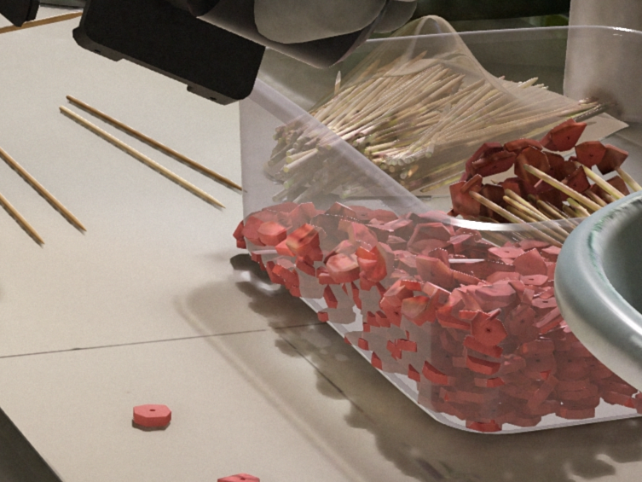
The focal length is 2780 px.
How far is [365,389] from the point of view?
3.612 feet

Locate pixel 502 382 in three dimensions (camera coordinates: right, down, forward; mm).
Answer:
(68, 53, 1042)

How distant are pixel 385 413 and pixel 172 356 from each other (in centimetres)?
10.1

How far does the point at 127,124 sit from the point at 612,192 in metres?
0.306

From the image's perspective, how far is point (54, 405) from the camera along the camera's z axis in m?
1.069

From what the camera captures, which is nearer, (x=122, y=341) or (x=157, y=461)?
(x=157, y=461)

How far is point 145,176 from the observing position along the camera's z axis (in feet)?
4.498

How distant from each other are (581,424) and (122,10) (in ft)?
0.845

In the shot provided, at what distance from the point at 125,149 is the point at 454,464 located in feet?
1.405

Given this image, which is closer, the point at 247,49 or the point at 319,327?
the point at 247,49

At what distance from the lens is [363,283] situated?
1100 millimetres

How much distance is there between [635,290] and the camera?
0.946m

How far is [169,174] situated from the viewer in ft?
4.488

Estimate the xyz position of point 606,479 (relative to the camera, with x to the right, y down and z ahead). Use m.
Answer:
(0.105, 0.088, 1.022)

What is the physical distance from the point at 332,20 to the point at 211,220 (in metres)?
0.501

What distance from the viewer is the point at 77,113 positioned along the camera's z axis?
1478 mm

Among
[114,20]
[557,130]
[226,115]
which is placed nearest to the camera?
[114,20]

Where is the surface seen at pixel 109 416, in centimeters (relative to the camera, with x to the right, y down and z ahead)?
(-8.1, 6.7, 106.1)

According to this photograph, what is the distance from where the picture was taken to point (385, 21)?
875mm

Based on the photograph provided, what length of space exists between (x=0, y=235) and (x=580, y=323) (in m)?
0.473

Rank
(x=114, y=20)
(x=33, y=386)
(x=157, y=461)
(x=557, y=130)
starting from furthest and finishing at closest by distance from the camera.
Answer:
(x=557, y=130)
(x=33, y=386)
(x=157, y=461)
(x=114, y=20)

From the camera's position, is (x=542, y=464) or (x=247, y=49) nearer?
(x=247, y=49)

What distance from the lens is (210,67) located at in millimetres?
962
